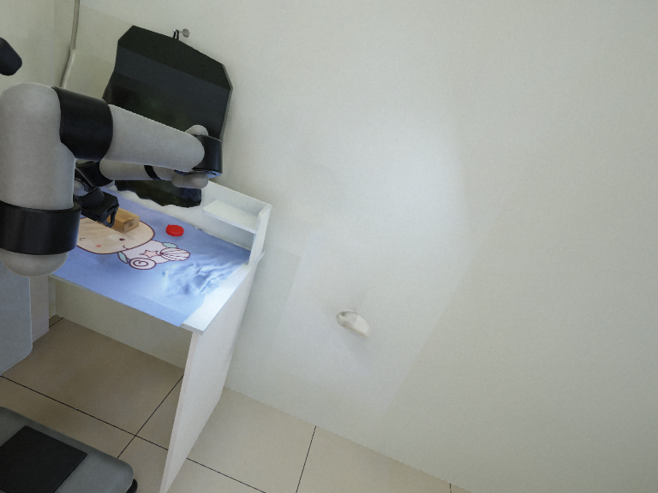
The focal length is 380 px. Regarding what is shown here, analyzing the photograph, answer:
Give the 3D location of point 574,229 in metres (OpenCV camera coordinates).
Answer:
(0.699, -0.048, 1.075)

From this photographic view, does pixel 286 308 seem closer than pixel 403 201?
No

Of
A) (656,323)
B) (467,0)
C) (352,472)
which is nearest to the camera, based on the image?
(467,0)

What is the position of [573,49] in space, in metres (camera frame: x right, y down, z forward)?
(0.592, -0.478, 0.914)

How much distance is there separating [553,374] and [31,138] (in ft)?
4.883

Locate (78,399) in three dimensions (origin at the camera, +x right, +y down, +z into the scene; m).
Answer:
(-0.912, 0.556, 1.374)

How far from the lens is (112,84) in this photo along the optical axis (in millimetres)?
1081

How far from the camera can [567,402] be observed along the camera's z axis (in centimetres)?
129.9

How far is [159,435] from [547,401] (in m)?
1.377

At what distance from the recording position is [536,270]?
1142 millimetres

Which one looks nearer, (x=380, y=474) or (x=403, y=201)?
(x=403, y=201)

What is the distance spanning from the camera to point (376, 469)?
1510mm

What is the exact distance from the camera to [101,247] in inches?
39.04

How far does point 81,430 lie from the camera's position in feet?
4.216

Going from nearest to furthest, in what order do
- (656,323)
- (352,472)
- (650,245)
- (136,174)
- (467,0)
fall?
1. (136,174)
2. (467,0)
3. (650,245)
4. (656,323)
5. (352,472)

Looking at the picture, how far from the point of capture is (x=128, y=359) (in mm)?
1581

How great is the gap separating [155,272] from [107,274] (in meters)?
0.107

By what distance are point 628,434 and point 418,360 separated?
747mm

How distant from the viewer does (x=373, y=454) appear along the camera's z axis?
156.2 cm

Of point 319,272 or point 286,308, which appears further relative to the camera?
point 286,308

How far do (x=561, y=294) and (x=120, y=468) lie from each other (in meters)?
1.380

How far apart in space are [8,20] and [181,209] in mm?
664

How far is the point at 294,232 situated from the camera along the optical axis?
4.145 feet
